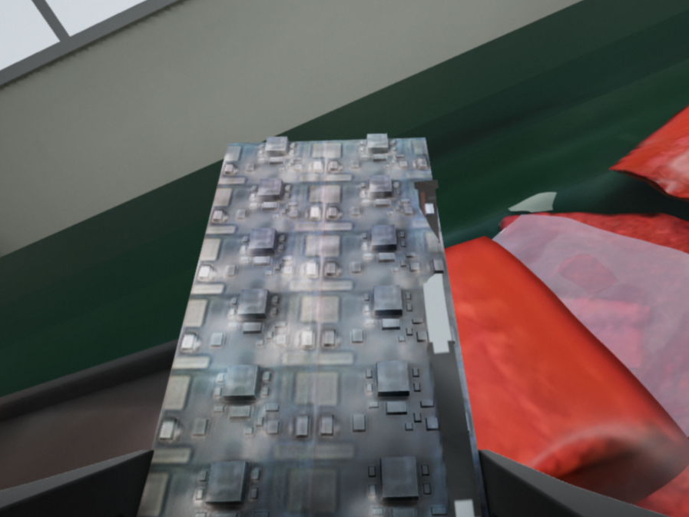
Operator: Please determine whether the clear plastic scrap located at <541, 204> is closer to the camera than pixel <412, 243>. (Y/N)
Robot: N
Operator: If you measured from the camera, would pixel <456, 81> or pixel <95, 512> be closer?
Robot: pixel <95, 512>
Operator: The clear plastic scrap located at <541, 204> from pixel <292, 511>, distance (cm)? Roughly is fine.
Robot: ~29 cm
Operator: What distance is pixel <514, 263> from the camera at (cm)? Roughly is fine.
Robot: ~26 cm
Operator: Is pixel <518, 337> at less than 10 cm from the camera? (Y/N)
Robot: N
